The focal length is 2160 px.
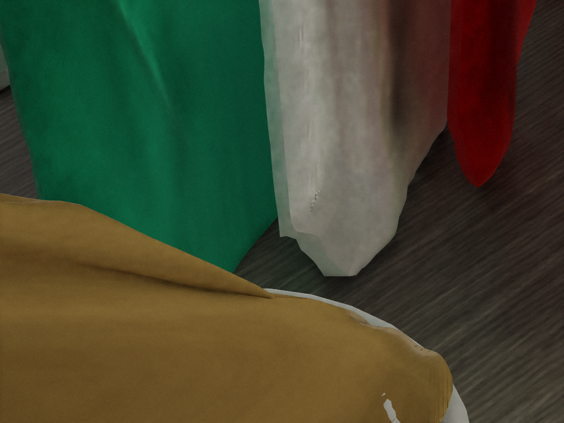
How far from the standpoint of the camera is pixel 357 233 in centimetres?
59.0

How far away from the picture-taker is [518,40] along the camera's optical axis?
2.094 ft

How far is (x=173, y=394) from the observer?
0.435m

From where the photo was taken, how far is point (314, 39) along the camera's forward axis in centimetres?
52.6

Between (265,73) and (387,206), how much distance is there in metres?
0.074

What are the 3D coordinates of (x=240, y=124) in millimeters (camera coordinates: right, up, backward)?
(-12, 25, -624)

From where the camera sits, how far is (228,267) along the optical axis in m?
0.626

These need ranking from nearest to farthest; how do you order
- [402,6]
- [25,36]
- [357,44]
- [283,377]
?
[283,377], [25,36], [357,44], [402,6]

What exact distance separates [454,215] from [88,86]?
154 mm

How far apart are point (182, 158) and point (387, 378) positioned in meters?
0.178

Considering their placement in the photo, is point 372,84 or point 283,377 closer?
point 283,377

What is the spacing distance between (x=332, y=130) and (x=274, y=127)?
19 mm

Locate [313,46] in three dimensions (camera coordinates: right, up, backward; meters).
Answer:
(0.008, 0.040, -0.526)

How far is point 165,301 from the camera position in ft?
1.427

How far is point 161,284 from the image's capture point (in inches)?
17.17

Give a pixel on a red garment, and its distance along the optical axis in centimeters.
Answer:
[480,65], 57.5 centimeters

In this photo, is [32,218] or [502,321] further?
[502,321]

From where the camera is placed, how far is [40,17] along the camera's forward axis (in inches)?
20.11
